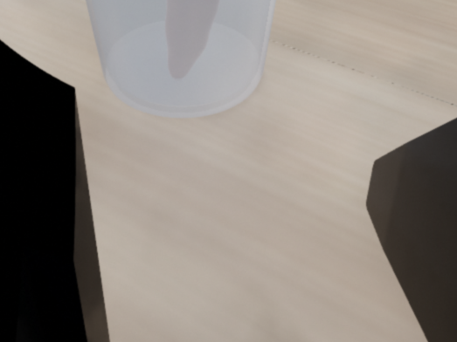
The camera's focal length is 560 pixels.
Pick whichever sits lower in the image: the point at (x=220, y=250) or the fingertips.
the point at (x=220, y=250)
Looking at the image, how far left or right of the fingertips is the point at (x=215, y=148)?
right by 6 millimetres
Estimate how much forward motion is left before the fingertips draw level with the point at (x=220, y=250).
approx. 29 millimetres
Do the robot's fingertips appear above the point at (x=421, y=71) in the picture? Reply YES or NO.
NO
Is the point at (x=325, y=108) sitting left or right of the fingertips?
right
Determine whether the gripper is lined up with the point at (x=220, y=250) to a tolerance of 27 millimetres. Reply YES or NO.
NO
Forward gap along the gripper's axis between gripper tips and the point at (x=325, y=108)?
approx. 94 millimetres
